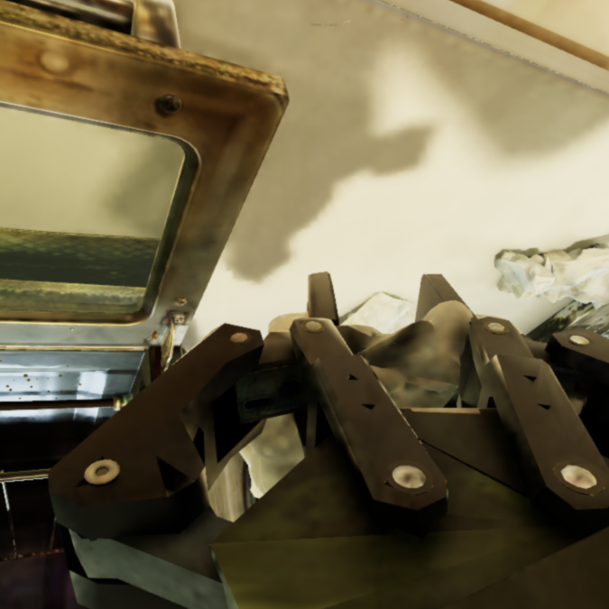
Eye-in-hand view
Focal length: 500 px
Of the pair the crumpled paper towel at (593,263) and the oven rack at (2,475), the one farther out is the crumpled paper towel.
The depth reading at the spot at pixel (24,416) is 384 mm.
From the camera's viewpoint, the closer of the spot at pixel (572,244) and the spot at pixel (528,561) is the spot at pixel (528,561).
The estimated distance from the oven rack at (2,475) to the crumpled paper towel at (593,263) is 462 mm.
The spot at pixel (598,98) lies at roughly 312 mm from the camera.
